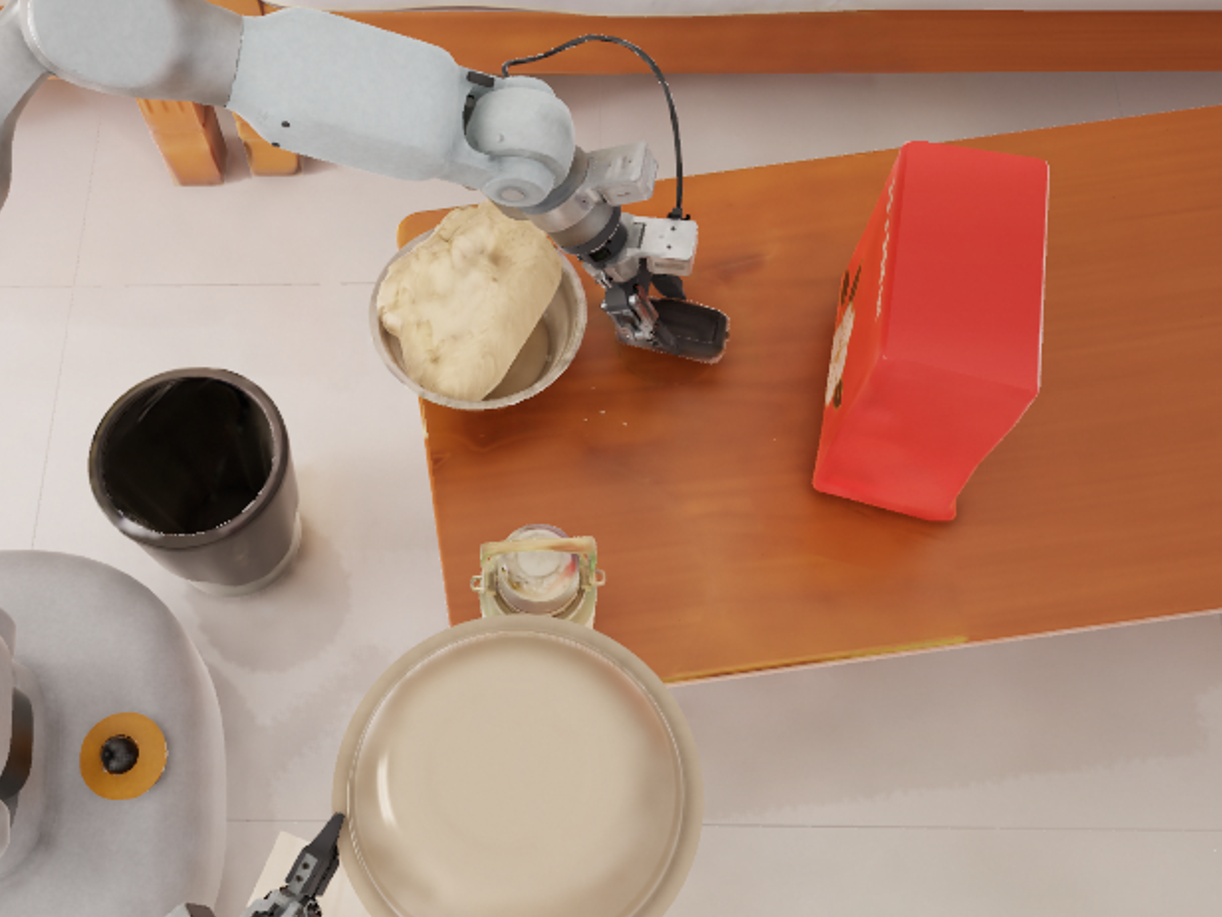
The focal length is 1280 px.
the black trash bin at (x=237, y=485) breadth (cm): 30.9
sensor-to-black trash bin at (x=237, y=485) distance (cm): 176.9
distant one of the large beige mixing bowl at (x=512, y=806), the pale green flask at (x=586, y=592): pale green flask
